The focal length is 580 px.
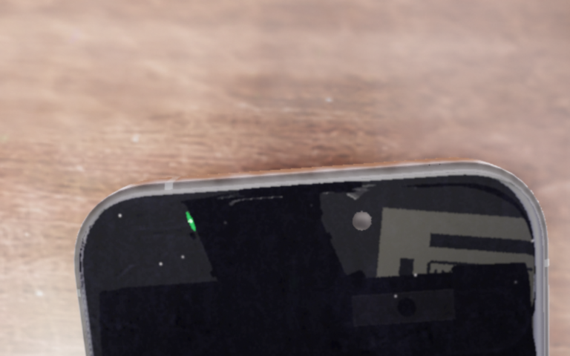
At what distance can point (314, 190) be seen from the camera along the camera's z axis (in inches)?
3.31

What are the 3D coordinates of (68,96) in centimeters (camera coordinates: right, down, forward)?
(-4.6, -1.7, 12.3)

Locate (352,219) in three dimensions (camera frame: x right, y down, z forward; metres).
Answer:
(0.010, 0.006, 0.084)

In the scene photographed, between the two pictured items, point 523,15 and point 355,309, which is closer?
point 355,309

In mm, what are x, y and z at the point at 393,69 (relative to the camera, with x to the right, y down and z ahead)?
(23, -23, 121)

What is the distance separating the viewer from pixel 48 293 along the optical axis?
131mm

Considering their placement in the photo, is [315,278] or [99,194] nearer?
[315,278]

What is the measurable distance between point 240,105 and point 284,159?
15 millimetres

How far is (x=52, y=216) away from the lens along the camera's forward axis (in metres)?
0.128

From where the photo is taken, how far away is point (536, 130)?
0.123 m

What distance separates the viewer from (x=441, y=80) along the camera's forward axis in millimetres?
122

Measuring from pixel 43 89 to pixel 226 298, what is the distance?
0.219 ft

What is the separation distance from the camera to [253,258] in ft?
0.281

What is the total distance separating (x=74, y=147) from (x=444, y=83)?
0.080m

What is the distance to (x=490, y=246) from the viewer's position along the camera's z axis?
0.085 metres

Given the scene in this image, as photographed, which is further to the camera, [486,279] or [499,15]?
[499,15]

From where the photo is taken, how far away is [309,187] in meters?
0.084

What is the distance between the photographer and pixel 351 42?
0.395 ft

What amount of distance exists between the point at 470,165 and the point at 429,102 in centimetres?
4.2

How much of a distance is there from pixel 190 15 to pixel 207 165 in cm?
3.1
